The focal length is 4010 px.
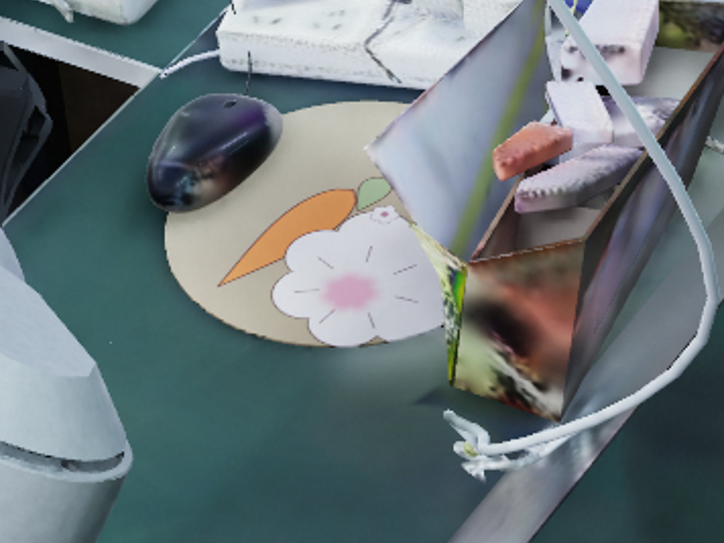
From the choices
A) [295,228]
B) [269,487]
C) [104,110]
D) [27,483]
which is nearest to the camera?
[27,483]

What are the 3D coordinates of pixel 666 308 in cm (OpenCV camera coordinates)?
(17.7, 2.1, 233.7)

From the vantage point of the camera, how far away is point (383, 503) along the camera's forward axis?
7.309 feet

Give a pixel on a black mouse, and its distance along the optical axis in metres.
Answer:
(196, 149), 2.430 metres

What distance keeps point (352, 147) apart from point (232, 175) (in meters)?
0.08

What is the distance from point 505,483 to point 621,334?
14.0cm

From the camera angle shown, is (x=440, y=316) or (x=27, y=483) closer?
(x=27, y=483)

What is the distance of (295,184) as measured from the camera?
8.028ft

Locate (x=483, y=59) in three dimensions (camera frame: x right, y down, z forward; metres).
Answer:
(0.069, -0.121, 2.307)

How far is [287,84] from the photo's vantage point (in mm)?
2529

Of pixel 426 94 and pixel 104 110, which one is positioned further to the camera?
pixel 104 110

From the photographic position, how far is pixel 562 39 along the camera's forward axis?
248.7 cm

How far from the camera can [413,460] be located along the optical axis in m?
2.25

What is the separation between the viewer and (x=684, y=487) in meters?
2.23

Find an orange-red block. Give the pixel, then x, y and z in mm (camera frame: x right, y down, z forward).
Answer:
(509,163), at (83, -60, 2248)

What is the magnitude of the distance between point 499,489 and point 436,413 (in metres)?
0.07

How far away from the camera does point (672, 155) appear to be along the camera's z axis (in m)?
2.30

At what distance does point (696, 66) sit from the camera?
7.717ft

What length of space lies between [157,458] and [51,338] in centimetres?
61.0
